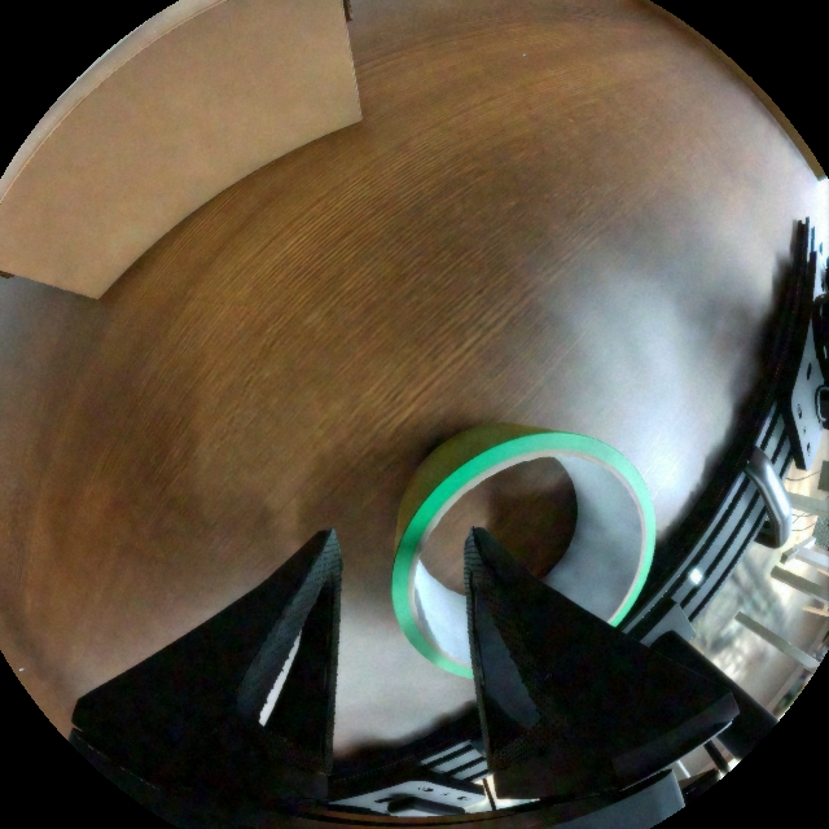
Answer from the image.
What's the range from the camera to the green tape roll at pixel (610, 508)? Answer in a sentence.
The z-distance from the camera to the green tape roll at pixel (610, 508) is 10.4 cm.

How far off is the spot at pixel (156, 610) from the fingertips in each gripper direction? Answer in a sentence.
In gripper coordinates, the offset from the fingertips to the spot at pixel (156, 610) is 15.8 cm to the left, 9.6 cm down and 0.9 cm forward.

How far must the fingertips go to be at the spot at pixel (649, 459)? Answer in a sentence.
Measured at the fingertips, my distance to the spot at pixel (649, 459) is 13.0 cm.

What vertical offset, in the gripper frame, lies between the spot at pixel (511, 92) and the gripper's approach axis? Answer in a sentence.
The TCP, moving up or down in the tool frame to center on the spot at pixel (511, 92), needs to go 20.4 cm up.

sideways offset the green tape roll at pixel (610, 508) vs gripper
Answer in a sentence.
Lining my fingers up with the green tape roll at pixel (610, 508) takes a sideways move of 7.7 cm to the right.

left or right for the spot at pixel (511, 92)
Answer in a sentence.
Horizontally, the spot at pixel (511, 92) is offset from the gripper to the right.

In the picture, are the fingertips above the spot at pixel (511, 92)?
No.

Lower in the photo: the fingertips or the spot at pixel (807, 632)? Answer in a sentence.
The spot at pixel (807, 632) is lower in the photo.

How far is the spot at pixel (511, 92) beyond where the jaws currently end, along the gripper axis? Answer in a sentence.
Moving straight along its axis, the tool tip reaches the level of the spot at pixel (511, 92) after 12.6 cm.

